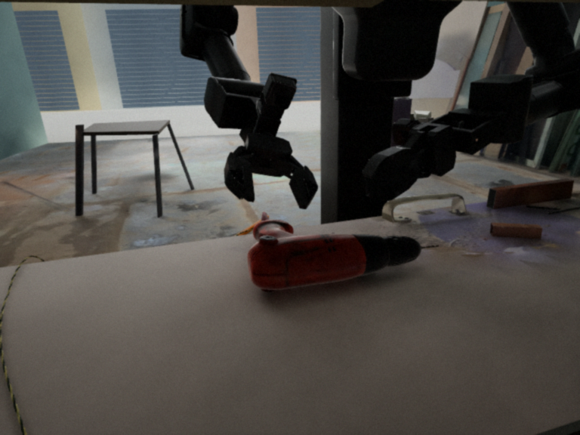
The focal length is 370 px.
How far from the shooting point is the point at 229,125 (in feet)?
2.446

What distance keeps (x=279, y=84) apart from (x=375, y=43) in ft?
0.801

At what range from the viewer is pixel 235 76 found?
768 millimetres

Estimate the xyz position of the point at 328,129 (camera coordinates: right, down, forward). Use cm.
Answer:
(10.4, -24.0, 100.0)

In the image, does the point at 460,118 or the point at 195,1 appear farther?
the point at 460,118

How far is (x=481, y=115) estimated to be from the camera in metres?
0.627

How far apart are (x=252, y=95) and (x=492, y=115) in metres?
0.447

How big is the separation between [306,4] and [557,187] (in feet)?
2.180

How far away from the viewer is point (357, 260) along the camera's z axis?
0.468 meters

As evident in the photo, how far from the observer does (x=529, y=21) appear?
30.73 inches

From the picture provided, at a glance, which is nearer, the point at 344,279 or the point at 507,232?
the point at 344,279

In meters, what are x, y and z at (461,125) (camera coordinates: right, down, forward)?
(0.300, -0.160, 0.640)

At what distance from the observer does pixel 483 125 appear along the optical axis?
603 millimetres

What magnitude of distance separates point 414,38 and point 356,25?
0.383 ft

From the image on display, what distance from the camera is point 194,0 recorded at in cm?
37.4

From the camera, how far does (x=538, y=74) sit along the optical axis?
0.820m

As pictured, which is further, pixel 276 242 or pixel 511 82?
pixel 511 82
